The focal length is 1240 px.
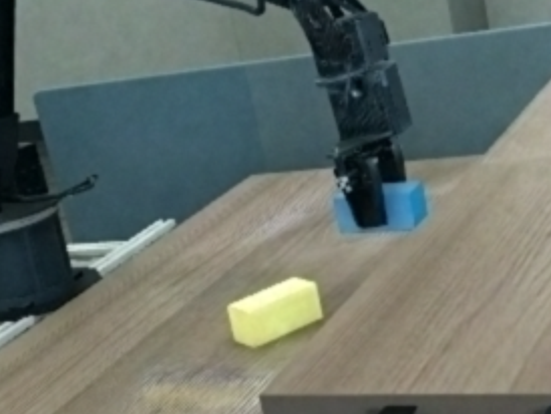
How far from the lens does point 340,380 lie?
0.471 metres

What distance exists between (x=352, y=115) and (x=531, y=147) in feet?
0.525

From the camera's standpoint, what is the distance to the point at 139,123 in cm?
166.5

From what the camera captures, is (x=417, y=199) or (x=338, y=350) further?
(x=417, y=199)

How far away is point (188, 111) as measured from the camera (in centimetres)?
162.8

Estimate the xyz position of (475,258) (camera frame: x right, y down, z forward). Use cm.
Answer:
(9.3, 2.4, 57.3)

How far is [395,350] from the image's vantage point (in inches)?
19.21

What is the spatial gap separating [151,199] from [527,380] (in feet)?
4.231

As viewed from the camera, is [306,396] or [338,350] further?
[338,350]

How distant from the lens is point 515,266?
552mm

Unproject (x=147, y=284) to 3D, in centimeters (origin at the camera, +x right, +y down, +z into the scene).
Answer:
(-11.0, 6.7, 107.5)

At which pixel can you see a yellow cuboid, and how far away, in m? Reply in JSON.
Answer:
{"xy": [300, 308], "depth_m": 0.891}

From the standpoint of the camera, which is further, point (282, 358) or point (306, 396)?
point (282, 358)

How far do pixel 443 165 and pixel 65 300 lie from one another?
1.330 feet

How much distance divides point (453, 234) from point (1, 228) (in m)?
0.562

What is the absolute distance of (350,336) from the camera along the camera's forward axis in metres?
0.512

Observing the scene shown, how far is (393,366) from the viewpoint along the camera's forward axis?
1.553 ft

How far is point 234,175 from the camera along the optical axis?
163.0 centimetres
